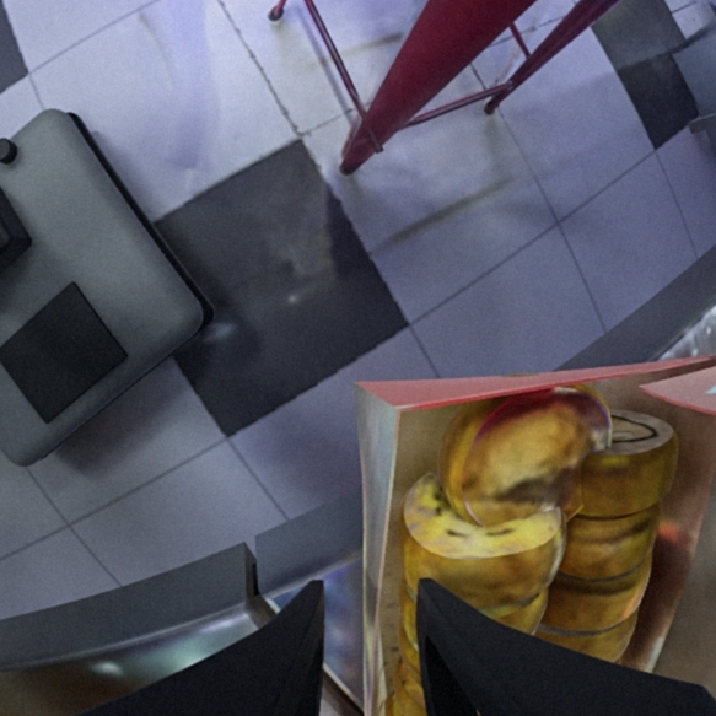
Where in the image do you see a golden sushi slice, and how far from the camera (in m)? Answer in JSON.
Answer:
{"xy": [619, 473], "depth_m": 0.114}

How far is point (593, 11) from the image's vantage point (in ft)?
1.62

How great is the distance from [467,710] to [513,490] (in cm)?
5.8

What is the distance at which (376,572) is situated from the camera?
103 mm

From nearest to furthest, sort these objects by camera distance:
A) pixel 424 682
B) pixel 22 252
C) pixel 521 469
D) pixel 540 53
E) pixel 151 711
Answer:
pixel 151 711 < pixel 424 682 < pixel 521 469 < pixel 22 252 < pixel 540 53

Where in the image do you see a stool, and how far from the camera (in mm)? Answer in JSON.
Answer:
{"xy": [477, 10], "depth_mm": 377}

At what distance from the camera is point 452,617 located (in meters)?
0.08

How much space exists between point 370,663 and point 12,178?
828 mm

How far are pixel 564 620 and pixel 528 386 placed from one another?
8.6 centimetres

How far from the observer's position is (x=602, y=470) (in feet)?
0.38

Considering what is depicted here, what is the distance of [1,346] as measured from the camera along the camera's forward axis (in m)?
0.64

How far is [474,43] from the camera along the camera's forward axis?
432mm

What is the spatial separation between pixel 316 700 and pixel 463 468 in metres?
0.07

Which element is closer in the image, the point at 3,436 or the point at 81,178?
the point at 81,178

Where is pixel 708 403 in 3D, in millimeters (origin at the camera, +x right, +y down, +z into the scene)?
(66, 12, 75)

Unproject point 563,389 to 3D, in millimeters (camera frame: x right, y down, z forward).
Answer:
(53, 10, 117)

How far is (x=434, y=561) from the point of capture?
113 mm

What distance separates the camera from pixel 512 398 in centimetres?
11.6

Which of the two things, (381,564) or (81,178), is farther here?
(81,178)
